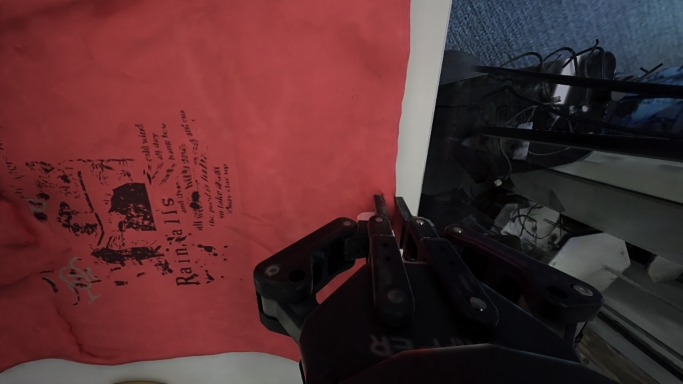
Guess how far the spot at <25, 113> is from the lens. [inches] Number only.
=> 6.6
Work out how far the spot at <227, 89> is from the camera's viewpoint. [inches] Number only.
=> 6.8
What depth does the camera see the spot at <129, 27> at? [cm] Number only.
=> 15.5
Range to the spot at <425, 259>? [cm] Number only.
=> 9.9
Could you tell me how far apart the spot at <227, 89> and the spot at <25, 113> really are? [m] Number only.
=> 0.152
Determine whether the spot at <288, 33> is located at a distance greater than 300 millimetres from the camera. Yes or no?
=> no
